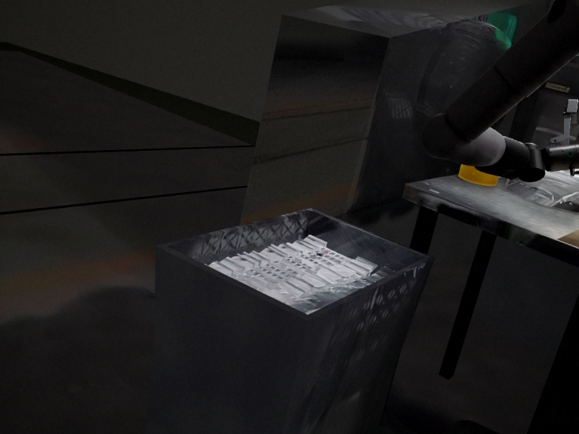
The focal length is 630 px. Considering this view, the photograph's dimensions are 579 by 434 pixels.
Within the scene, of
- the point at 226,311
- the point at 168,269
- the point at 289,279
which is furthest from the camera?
the point at 289,279

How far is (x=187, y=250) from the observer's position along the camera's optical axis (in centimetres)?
144.3

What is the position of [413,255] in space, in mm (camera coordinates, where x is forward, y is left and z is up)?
(1622, -319, -98)

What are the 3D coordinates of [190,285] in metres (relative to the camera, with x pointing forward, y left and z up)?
(1.338, 0.210, -0.146)

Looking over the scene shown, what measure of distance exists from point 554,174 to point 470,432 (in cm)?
70.5

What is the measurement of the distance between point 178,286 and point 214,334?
13.2 cm

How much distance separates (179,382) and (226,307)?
0.279 meters

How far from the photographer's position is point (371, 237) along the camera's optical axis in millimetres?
1691

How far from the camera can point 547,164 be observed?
4.681 ft

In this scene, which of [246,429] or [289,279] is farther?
[289,279]

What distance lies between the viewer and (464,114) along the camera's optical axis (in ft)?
3.858

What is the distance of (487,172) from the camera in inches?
55.37

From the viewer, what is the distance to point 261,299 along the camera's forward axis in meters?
1.217

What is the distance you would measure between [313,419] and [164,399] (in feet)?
1.192

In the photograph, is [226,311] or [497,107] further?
[226,311]

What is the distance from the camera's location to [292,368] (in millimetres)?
1208

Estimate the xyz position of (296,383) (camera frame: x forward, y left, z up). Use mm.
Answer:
(1226, -14, -323)

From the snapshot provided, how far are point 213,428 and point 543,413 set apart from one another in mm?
688

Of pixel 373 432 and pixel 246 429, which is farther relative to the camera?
pixel 373 432

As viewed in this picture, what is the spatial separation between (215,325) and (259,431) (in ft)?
0.776

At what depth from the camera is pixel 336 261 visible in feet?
5.365

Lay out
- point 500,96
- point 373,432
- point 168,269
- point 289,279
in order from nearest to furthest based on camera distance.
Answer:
point 500,96 < point 168,269 < point 289,279 < point 373,432

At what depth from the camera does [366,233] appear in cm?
169.8
